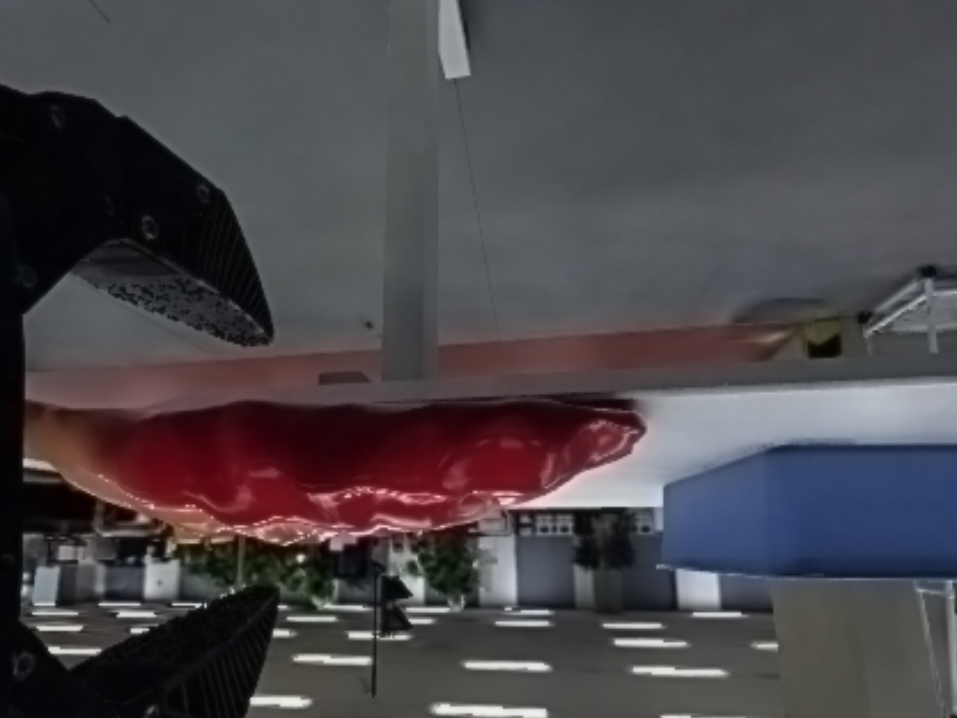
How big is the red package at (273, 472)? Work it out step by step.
Physical size ≈ 19.5 cm
Edges: (60, 472), (580, 472)
Size in the image = 580 - 60 = 520 px
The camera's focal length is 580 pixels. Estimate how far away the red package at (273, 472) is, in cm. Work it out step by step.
Depth = focal length * physical size / size in the image = 580 * 19.5 / 520 = 21.8 cm
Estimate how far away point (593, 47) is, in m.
1.00
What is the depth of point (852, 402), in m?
0.23
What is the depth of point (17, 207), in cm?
10.4
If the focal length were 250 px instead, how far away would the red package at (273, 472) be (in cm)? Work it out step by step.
Depth = focal length * physical size / size in the image = 250 * 19.5 / 520 = 9.4 cm
